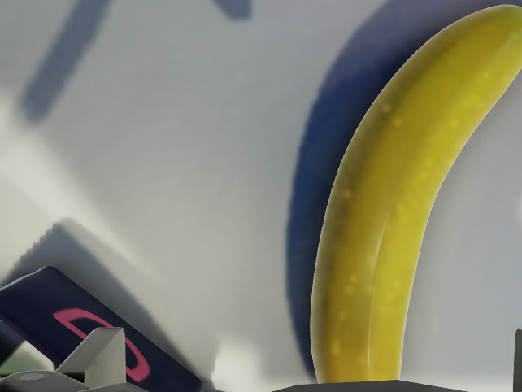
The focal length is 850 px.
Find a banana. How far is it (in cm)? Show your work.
Location: (443, 84)
Edge pixels: (317, 379), (498, 5)
Size in pixels = √((498 − 317)² + (379 − 5)²) = 415 px
True size ≈ 14.8 cm
Depth = focal length × true size ÷ size in pixels = 850 × 14.8 ÷ 415 = 30.3 cm
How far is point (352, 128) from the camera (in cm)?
32.6
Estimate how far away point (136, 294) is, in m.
0.335
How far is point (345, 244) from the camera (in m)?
0.297
